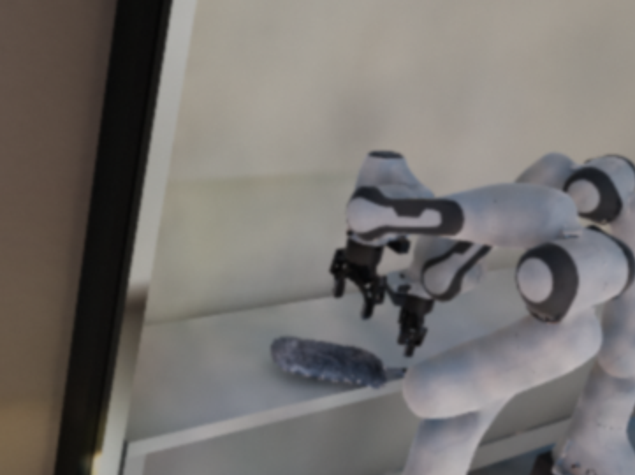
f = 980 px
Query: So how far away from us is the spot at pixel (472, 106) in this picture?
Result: roughly 275cm
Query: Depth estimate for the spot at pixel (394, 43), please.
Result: roughly 247cm
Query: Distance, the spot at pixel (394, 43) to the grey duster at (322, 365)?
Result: roughly 83cm
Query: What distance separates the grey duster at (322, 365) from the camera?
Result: roughly 233cm
